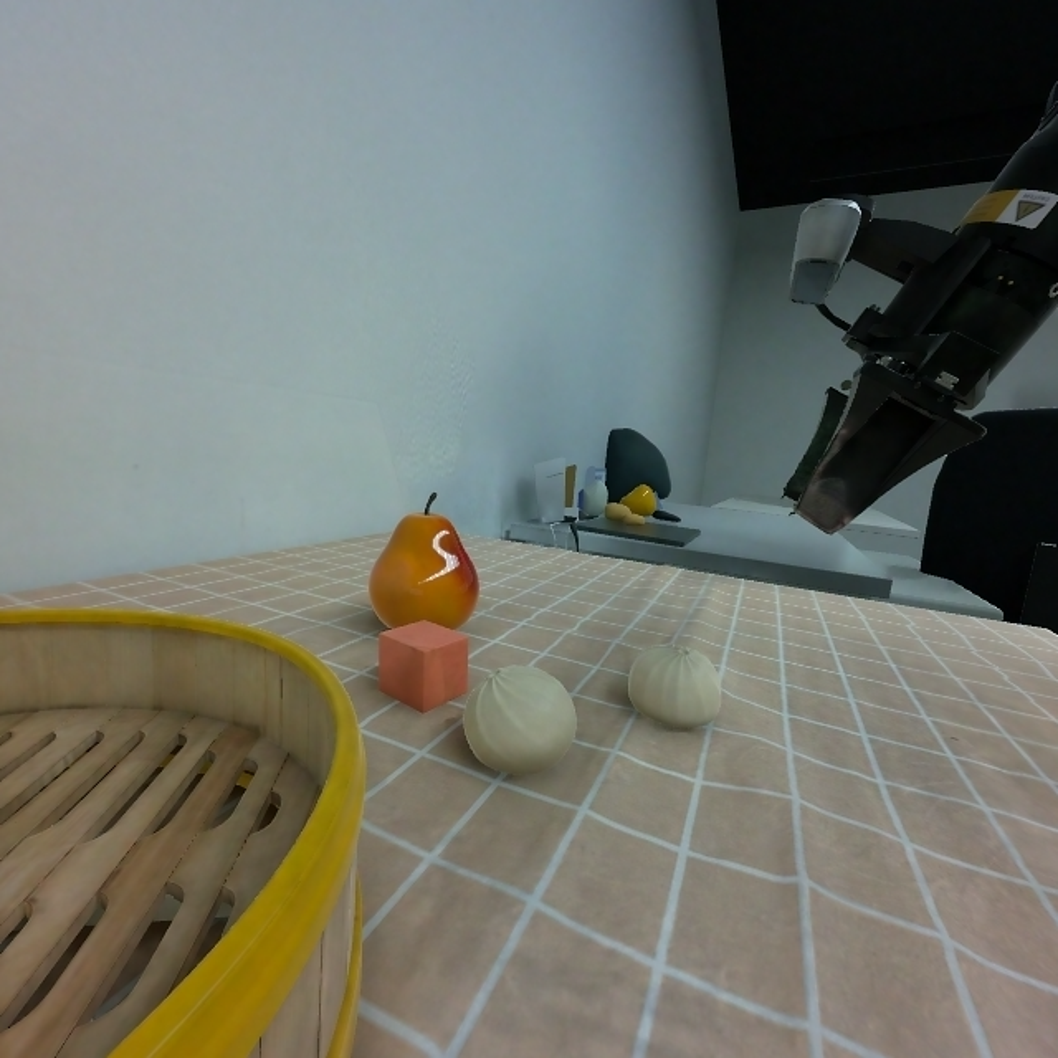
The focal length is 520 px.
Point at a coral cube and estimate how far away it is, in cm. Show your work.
Pixel: (432, 680)
Endpoints: (378, 667), (467, 667)
Size in the image = 467 - 378 = 89 px
Actual size ≈ 4.9 cm
Depth = focal length * actual size / size in the image = 520 * 4.9 / 89 = 28.6 cm
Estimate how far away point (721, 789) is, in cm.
22.7
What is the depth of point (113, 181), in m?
0.429
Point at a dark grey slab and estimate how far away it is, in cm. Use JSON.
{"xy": [619, 528], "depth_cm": 114.3}
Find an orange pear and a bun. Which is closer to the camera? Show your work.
Orange pear: at (415, 586), depth ≈ 35.1 cm
Bun: at (665, 678), depth ≈ 27.6 cm
Comparison: 27.6 < 35.1
Closer to the camera: bun
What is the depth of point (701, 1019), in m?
0.133
